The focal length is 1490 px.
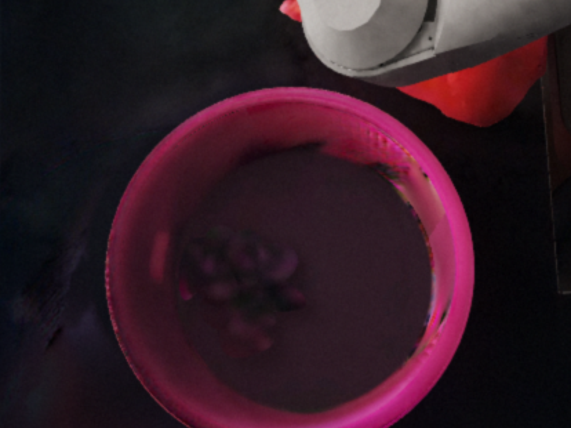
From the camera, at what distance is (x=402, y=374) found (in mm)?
1428

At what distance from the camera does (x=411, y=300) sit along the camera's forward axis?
4.862 ft

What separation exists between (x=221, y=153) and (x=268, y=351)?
0.658 feet

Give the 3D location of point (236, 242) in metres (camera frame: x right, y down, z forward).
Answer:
(-0.049, 0.028, 1.499)

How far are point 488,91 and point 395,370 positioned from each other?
0.284 m

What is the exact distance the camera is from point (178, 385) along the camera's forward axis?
1411mm

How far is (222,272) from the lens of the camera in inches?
58.59

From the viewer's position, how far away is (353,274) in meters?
1.495

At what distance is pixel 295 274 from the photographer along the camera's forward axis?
150.4 centimetres

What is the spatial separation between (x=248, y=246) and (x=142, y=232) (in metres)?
0.113

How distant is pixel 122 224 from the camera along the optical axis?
1428mm

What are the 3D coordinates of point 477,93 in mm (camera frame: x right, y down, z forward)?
(185, -117, 1460)

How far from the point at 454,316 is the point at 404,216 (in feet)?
0.538

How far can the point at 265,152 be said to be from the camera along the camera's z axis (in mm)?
1515

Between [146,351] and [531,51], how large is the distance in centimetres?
46.3

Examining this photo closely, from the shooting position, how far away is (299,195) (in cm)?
151.9

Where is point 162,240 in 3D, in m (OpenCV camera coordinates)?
(-0.123, 0.027, 1.486)
